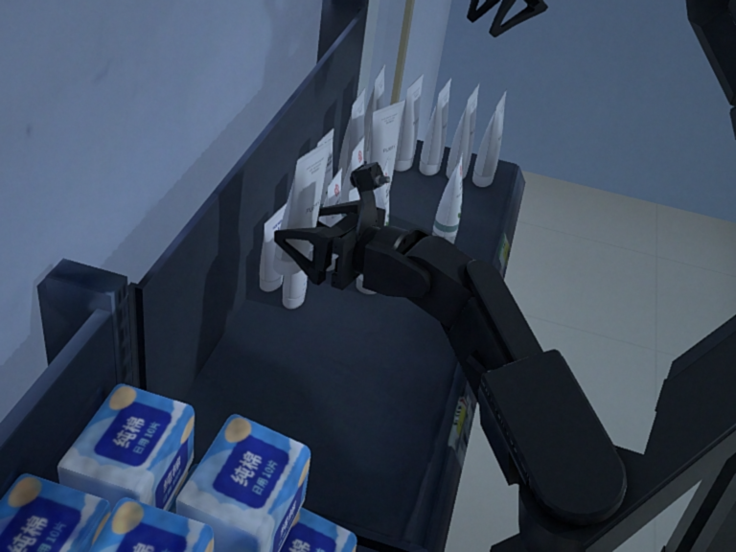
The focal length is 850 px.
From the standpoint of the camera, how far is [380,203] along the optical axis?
3.831 ft

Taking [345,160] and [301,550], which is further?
[345,160]

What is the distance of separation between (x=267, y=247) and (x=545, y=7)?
0.487 meters

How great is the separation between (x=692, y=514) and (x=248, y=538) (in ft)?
3.197

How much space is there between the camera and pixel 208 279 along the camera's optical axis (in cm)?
101.4

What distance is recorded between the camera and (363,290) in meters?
1.238

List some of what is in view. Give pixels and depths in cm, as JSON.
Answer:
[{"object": "large white tube", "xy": [308, 172], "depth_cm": 95.6}]

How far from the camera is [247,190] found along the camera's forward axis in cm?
107.9

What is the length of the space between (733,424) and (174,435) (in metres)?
0.502

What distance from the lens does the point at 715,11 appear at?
1.235 meters

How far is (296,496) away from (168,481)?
0.391 ft

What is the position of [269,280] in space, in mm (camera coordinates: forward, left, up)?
(1203, 138, -6)

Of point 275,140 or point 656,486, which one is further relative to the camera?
point 275,140

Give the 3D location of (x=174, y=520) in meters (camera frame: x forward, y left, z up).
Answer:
(0.664, 0.150, -0.190)

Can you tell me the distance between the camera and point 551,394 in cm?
78.3

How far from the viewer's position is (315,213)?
3.294 ft

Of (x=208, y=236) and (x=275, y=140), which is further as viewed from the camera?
(x=275, y=140)

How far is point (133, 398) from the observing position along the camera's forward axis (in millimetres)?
799
